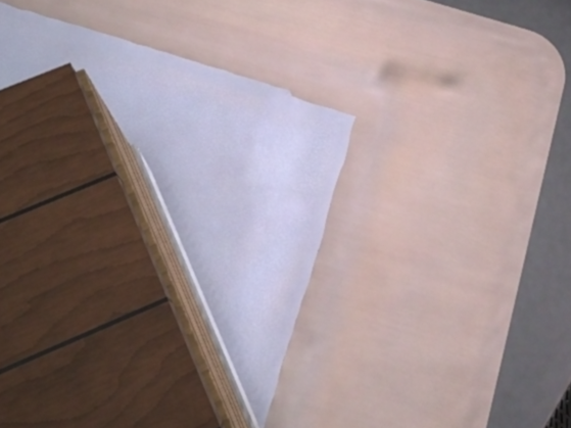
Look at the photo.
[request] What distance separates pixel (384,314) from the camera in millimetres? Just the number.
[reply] 327
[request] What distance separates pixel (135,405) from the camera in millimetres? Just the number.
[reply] 162
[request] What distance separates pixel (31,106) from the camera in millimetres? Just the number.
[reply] 174
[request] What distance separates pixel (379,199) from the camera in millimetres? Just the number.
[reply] 338
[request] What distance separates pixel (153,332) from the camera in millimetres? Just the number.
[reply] 165
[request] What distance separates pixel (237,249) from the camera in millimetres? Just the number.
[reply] 308
